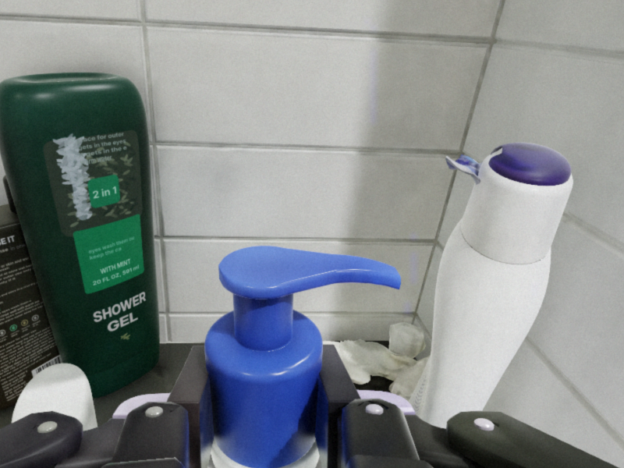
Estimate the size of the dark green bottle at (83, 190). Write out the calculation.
Real size ≈ 19.9 cm
Opposite edges: (60, 72), (118, 364)
Apparent size = √((118 - 60)² + (364 - 72)²) = 298 px
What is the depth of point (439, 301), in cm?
17.1
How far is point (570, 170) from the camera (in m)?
0.154
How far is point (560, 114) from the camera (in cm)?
23.5
